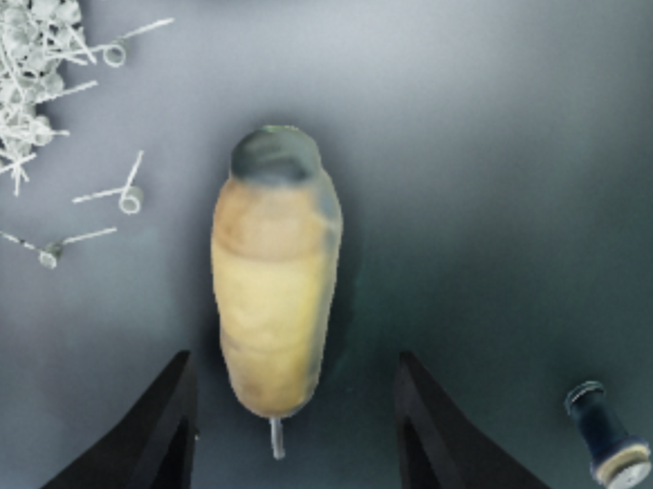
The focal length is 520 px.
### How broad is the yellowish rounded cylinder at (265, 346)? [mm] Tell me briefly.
Something like 24 millimetres.

